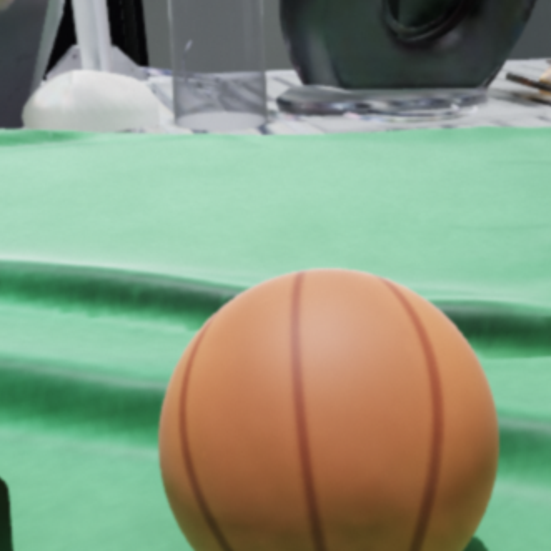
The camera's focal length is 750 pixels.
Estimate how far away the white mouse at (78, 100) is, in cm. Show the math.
Real span: about 9.0 cm
Endpoints: (28, 98), (158, 104)
Span in pixels = sqrt((158 - 28)^2 + (104 - 98)^2) = 130 px
Distance from the camera = focal length * real span / span in pixels = 750 * 9.0 / 130 = 51.9 cm
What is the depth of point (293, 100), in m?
0.575
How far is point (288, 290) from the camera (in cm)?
12.1
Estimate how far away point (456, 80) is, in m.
0.642
